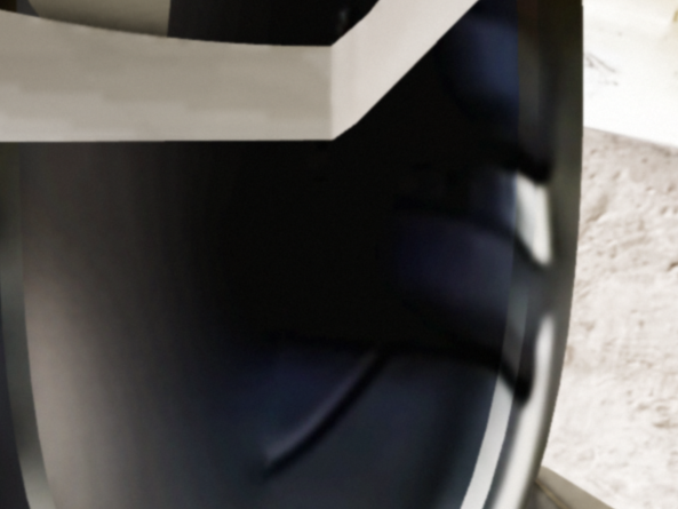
Input: How far does point (405, 346) lie from the point of view of this shot?
Output: About 9.7 centimetres.
Input: Work out how far point (284, 470) is from the camera's viewpoint.
Output: About 9.6 centimetres.
Input: What's the distance between point (167, 203) and point (200, 316)?
Output: About 1.8 centimetres.
Input: Is it more than 5 centimetres from the camera to point (347, 203)?
Output: Yes.
Input: What's the distance from my viewpoint to point (540, 105)?
Output: About 9.2 centimetres.
Input: What's the range from the camera to point (167, 203)?
Output: About 9.4 centimetres.
